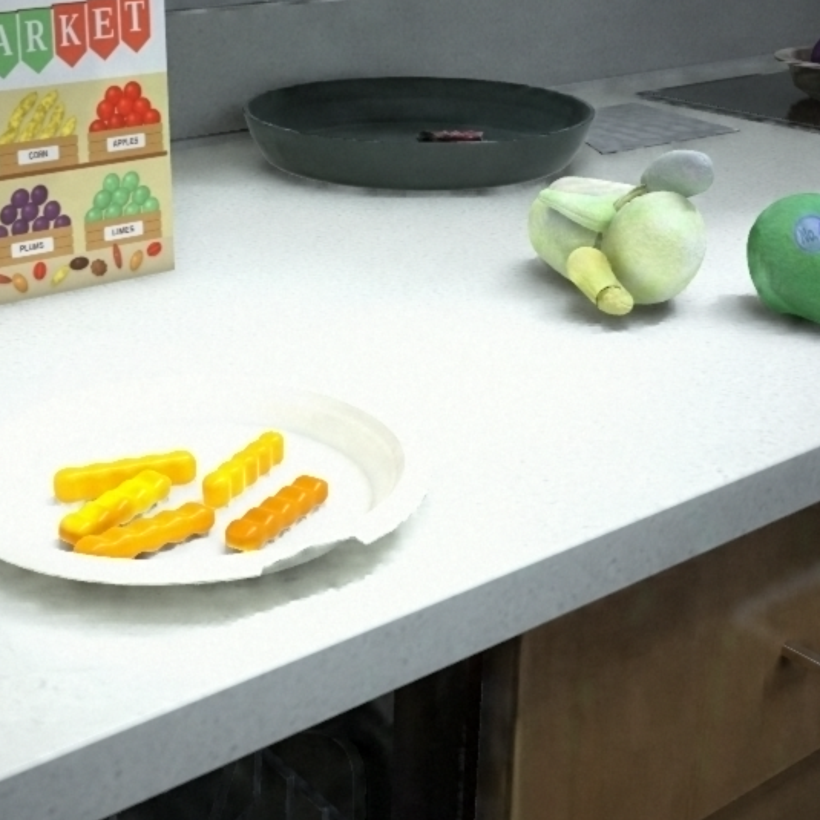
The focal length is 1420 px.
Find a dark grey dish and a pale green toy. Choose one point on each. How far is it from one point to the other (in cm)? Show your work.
Dark grey dish: at (313, 115), depth ≈ 114.0 cm
Pale green toy: at (595, 246), depth ≈ 73.2 cm
Offset in the image plane ≈ 21.7 cm
Depth offset = 114.0 - 73.2 = 40.8 cm
Straight-line distance = √(offset in the image plane² + depth offset²) = √(21.7² + 40.8²) = 46.2 cm
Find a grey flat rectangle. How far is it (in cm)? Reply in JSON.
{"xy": [609, 123], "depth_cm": 117.4}
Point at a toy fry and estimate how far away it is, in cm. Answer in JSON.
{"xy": [152, 528], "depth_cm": 48.5}
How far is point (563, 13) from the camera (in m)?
1.295
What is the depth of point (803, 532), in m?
0.626
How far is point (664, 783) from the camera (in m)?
0.622
